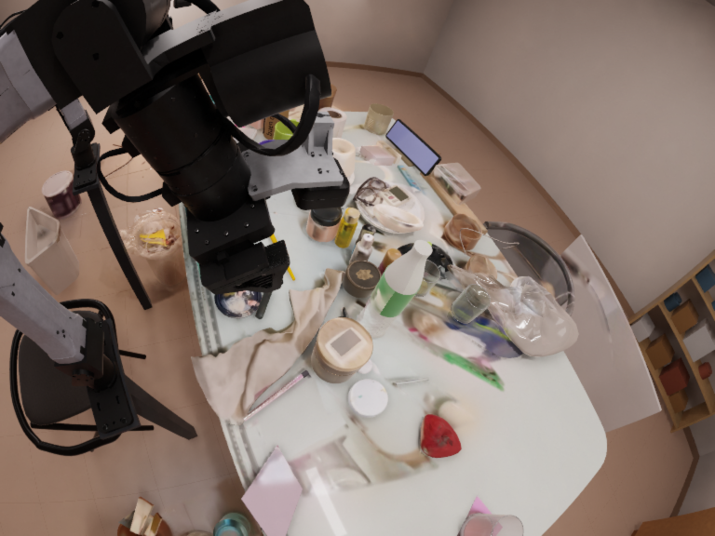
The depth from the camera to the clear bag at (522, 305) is 70.4 centimetres.
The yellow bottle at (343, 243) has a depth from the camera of 71.4 centimetres.
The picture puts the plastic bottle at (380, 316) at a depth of 53.9 centimetres.
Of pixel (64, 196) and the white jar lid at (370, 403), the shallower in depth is the white jar lid at (370, 403).
